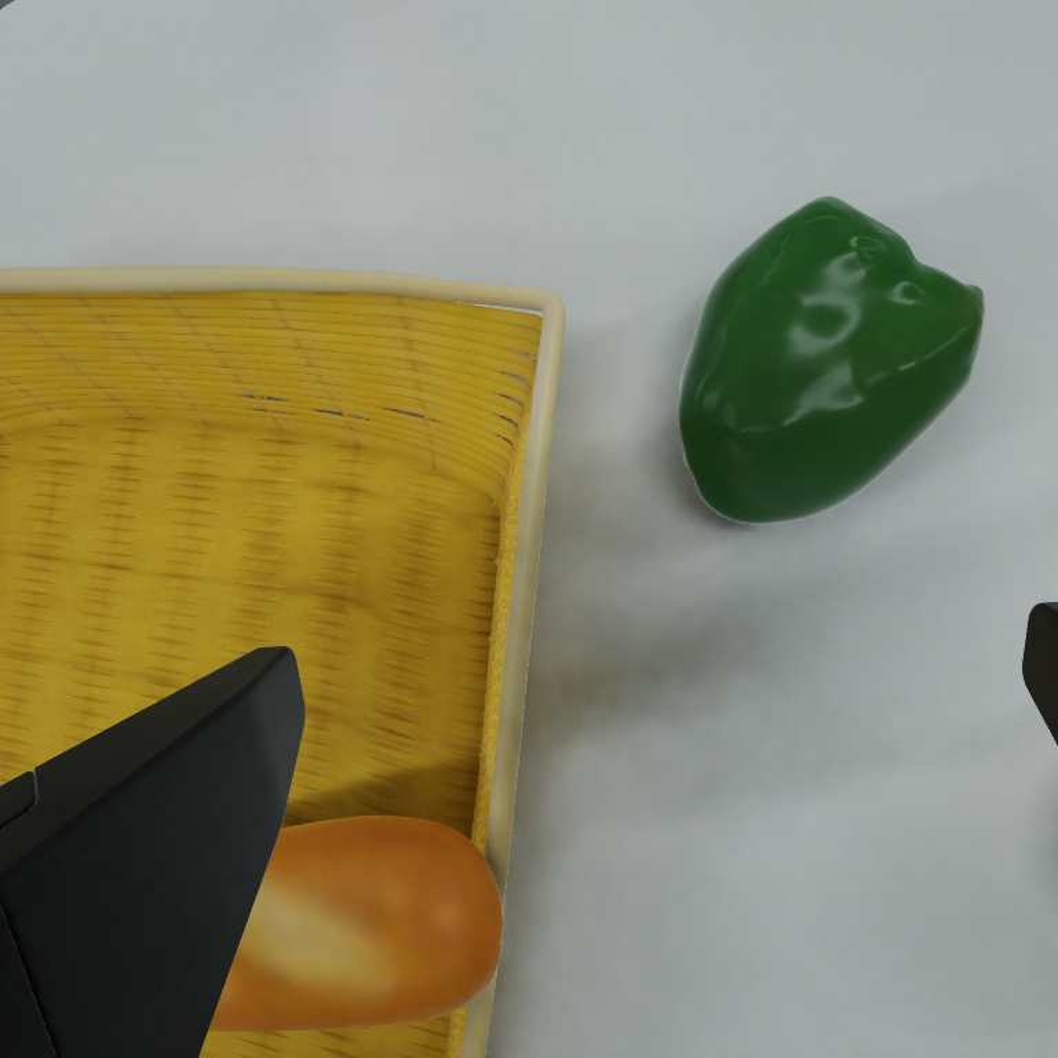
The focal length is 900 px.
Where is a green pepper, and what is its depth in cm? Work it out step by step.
Position in the image: (784, 379)
Edges: (694, 480), (916, 259)
Span in the image = sqrt((916 - 694)^2 + (480 - 259)^2) = 313 px
Real span: about 8.6 cm
Distance from the camera = focal length * real span / span in the image = 900 * 8.6 / 313 = 24.7 cm
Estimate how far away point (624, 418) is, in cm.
33.4
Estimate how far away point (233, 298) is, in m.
0.297
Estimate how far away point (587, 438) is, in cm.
33.8
